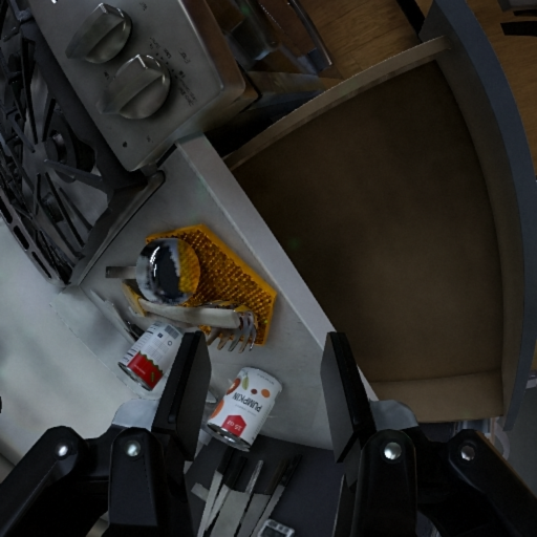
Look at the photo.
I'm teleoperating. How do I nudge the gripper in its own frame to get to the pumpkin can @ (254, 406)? 1.9 cm left; 26.7 cm down; 14.7 cm forward
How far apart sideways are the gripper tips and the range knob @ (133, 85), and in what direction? 9.1 cm left
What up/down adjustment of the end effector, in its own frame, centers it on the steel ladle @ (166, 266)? 3.8 cm down
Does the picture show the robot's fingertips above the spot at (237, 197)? no
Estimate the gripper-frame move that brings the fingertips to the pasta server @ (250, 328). 1.8 cm left; 12.3 cm down; 15.4 cm forward
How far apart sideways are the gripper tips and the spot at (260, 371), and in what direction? 1.0 cm left
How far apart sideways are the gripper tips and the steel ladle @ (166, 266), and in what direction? 9.0 cm left
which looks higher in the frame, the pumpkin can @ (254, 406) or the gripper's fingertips the gripper's fingertips
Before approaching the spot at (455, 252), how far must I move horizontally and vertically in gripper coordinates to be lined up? 27.9 cm right; 6.5 cm down
